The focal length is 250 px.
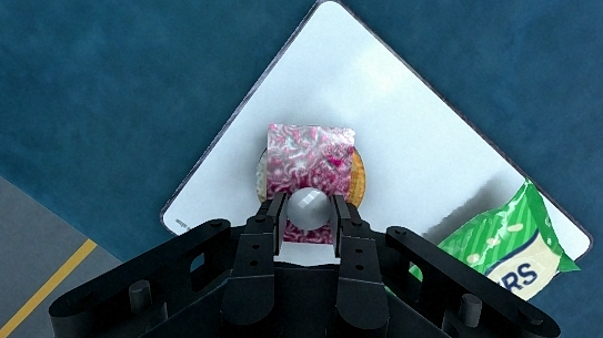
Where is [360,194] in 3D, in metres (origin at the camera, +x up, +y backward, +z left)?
(-0.017, -0.169, -0.040)

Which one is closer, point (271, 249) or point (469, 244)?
point (271, 249)

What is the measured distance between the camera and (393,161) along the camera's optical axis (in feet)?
0.61

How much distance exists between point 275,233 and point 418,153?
12.5 centimetres

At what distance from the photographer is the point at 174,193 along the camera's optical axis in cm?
20.3

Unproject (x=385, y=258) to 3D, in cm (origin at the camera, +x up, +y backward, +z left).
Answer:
(-3.9, -10.6, -3.6)

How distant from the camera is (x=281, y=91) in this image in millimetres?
177

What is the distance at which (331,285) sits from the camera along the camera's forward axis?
0.251ft

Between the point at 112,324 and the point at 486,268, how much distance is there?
8.00 inches

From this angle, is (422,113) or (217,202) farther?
(217,202)

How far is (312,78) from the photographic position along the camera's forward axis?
0.17 m

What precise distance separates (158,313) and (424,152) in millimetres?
182

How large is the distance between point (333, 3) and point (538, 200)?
189 mm

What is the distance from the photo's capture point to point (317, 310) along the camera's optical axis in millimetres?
67

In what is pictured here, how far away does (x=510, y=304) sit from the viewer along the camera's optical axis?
0.07 m

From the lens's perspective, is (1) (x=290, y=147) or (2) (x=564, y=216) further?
(2) (x=564, y=216)

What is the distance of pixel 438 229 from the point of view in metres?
0.20
